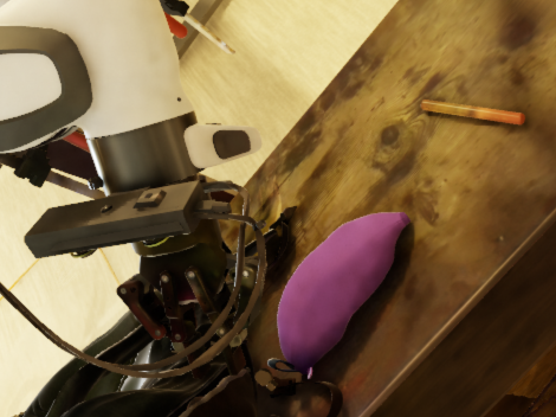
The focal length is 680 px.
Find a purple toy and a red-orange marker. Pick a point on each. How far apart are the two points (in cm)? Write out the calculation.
Purple toy: at (323, 315), depth ≈ 72.6 cm
Red-orange marker: at (471, 113), depth ≈ 73.4 cm
Difference across the image ≈ 27.0 cm
Depth difference = 73.4 - 72.6 = 0.8 cm
Straight-line distance = √(difference across the image² + depth difference²) = √(27.0² + 0.8²) = 27.0 cm
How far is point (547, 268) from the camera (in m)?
0.967
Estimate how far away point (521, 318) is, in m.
0.966
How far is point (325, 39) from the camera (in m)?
1.985
